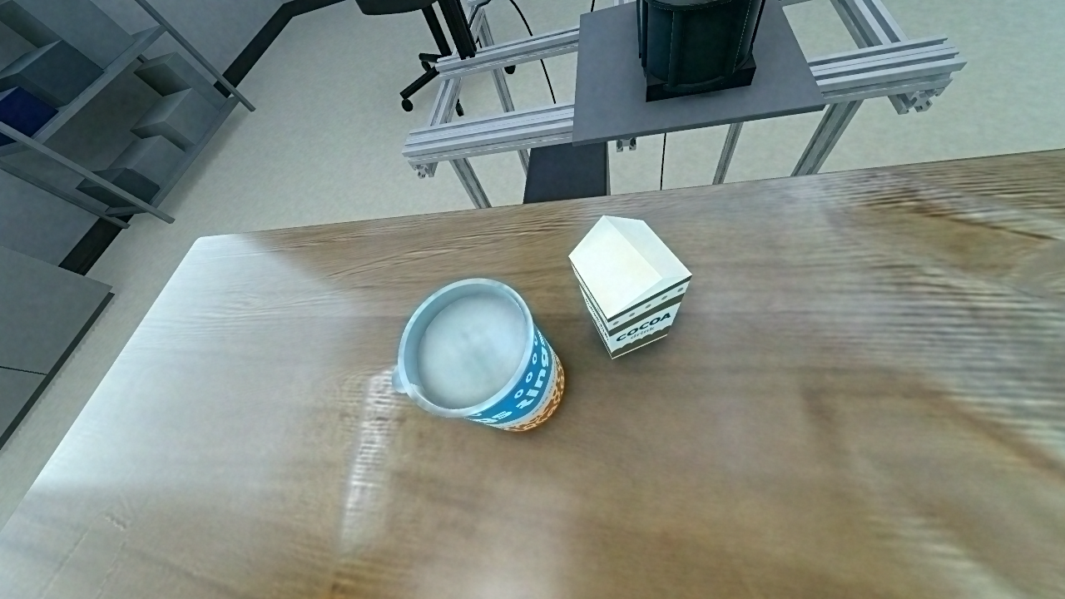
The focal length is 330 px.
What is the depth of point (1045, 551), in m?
0.135
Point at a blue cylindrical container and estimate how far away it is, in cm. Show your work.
Pixel: (472, 337)
Opposite edges: (468, 419), (503, 283)
Size in pixels = √((503 - 468)² + (419 - 283)²) = 140 px
Physical size ≈ 6.2 cm
Distance = focal length · physical size / size in pixels = 330 · 6.2 / 140 = 14.6 cm
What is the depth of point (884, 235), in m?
0.206
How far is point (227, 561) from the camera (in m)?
0.214
